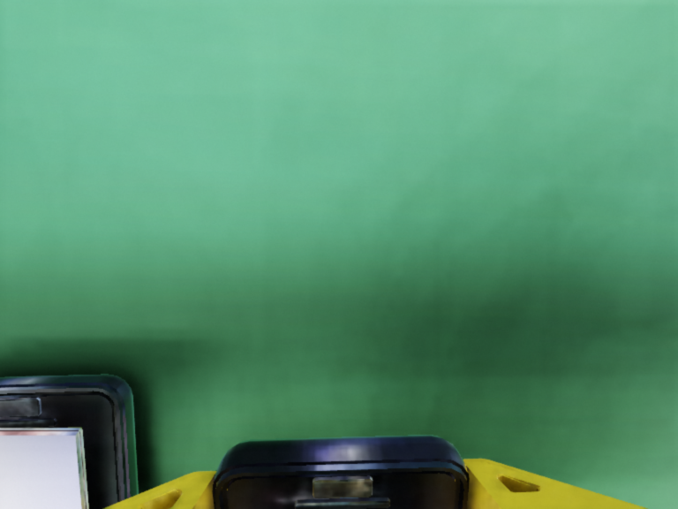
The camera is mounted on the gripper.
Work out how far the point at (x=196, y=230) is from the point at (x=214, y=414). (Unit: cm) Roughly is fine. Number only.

5

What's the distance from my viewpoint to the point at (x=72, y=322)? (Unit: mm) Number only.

107

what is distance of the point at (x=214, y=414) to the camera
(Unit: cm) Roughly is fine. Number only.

11

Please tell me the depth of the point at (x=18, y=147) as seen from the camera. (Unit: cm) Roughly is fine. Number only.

10

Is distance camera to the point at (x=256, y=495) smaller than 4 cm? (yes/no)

no

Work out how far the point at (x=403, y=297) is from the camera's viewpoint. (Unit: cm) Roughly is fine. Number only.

11

